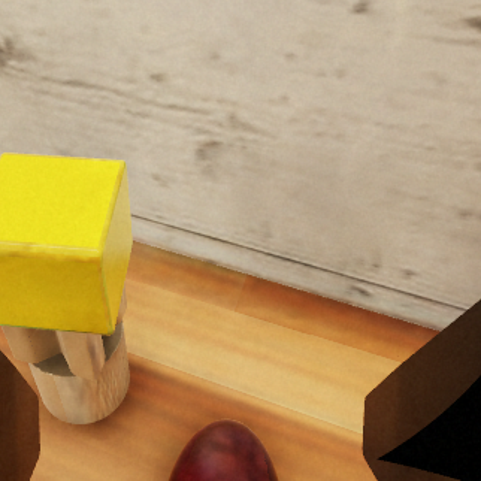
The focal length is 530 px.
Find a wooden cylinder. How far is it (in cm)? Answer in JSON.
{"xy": [76, 398], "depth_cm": 14.8}
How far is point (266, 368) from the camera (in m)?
0.17
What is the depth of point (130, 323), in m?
0.19
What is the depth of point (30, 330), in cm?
13.2
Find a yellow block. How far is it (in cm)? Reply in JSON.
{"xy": [18, 236], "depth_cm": 10.4}
